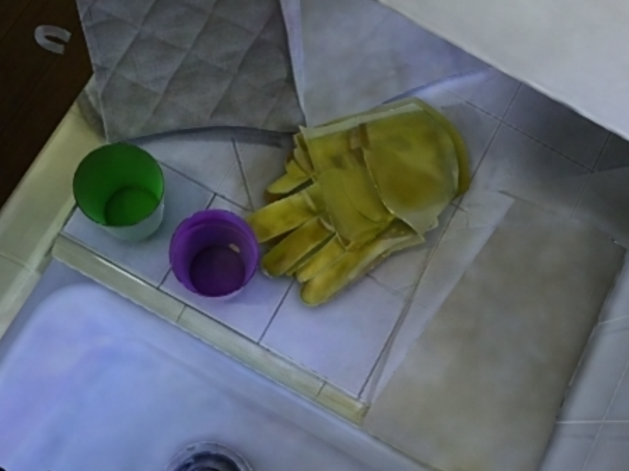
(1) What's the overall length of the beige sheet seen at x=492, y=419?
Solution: ~283 mm
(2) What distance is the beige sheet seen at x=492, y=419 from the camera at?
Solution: ~679 mm
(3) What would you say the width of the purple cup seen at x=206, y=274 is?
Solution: ~78 mm
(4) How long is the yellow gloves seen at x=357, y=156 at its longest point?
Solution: ~228 mm
